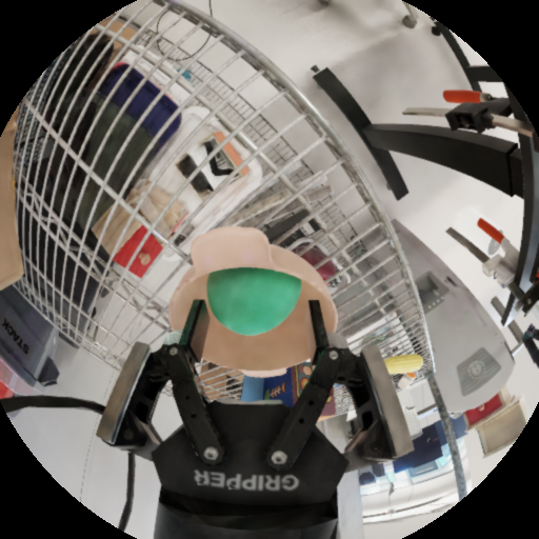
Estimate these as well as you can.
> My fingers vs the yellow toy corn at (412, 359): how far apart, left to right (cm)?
Something like 24.6 centimetres to the right.
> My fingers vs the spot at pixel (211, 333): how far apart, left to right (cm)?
Something like 4.5 centimetres to the left.
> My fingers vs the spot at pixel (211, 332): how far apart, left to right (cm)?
Something like 4.5 centimetres to the left.
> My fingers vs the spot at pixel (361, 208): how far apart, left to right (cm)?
Something like 7.9 centimetres to the right.
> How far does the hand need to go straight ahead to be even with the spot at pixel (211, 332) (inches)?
Roughly 0.3 inches ahead of the tips.
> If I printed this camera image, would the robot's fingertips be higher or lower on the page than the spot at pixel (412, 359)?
The robot's fingertips are higher in the camera image.
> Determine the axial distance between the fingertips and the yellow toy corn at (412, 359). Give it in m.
Looks like 0.021 metres.
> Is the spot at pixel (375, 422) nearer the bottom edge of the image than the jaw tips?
Yes.
